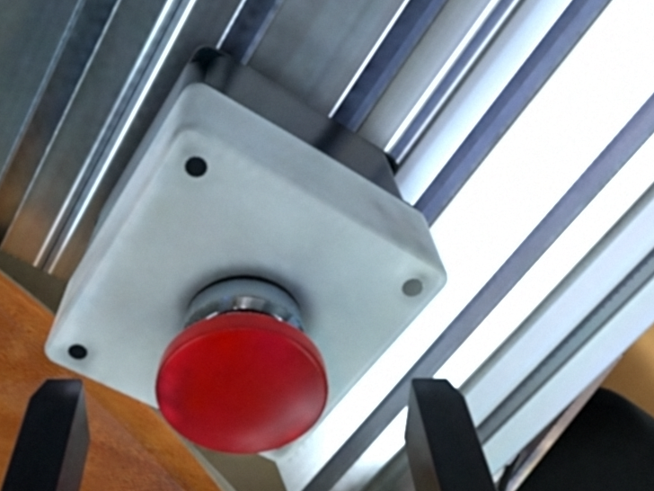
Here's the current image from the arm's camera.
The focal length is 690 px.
- the surface at (x=493, y=122) horizontal side vs hand: right
- lateral correction for the surface at (x=629, y=81) (inches; use signs: + is right): +4.5
- end effector to the surface at (x=629, y=81) axial (inches): 3.9
- fingertips to the surface at (x=493, y=122) along approach axis (inches): 4.3
